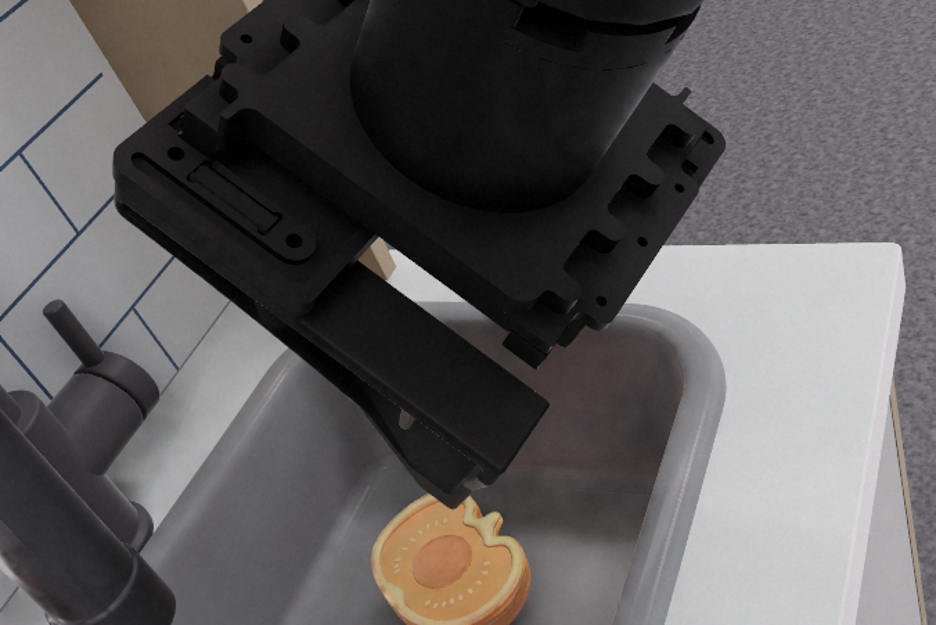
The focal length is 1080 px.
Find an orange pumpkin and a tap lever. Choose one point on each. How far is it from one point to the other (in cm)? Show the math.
Orange pumpkin: at (435, 591), depth: about 36.4 cm
Tap lever: at (111, 370), depth: about 36.9 cm
Offset in the image plane: about 13.4 cm
Depth offset = 36.9 - 36.4 = 0.5 cm
Distance = sqrt(offset in the image plane^2 + depth offset^2) = sqrt(13.4^2 + 0.5^2) = 13.4 cm
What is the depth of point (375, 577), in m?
0.375
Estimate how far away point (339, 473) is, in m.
0.439
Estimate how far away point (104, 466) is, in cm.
36.0
